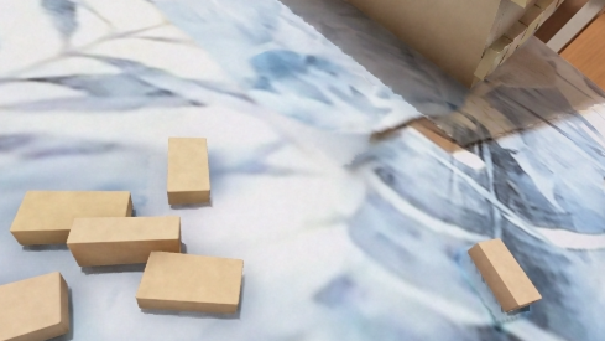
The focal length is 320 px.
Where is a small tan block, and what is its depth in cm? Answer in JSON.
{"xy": [511, 294], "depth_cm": 9.0}
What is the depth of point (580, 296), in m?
0.106
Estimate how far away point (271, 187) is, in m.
0.098
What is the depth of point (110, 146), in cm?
9.1
